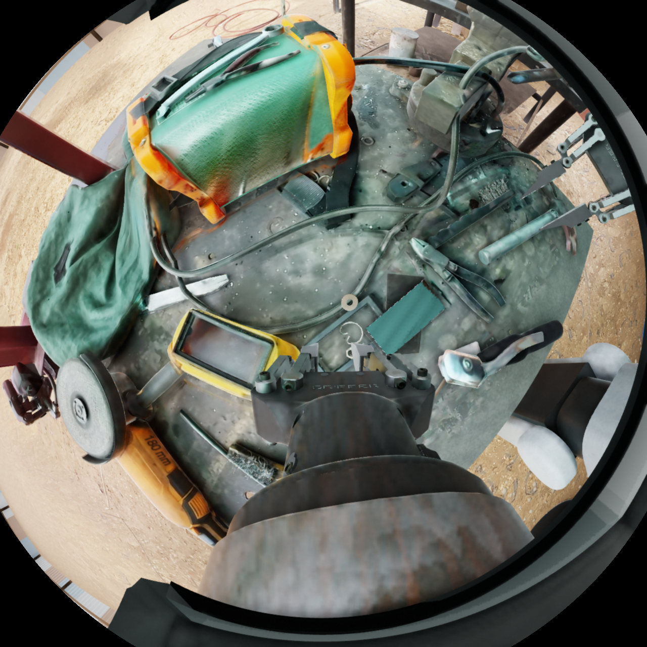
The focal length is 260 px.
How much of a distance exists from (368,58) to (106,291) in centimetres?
53.2

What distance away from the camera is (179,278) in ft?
1.106

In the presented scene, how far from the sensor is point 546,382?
1.275 feet

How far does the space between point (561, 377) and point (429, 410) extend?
48.1 cm

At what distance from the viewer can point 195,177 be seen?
25.4cm

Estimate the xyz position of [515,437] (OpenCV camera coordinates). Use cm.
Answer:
(43.3, 25.7, 42.8)

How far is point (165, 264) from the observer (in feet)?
1.034

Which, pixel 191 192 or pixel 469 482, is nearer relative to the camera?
pixel 469 482

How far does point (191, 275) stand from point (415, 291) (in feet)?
1.030

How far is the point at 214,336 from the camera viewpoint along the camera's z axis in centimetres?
29.4

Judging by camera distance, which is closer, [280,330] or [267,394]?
[267,394]

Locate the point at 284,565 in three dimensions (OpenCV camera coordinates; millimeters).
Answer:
(-5, 31, 22)

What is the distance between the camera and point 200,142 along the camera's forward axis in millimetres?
207

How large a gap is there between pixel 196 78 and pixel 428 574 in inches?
13.49

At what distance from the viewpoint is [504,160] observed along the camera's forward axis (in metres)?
0.320

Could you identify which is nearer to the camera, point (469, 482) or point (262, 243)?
point (469, 482)

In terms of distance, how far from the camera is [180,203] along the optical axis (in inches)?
12.08
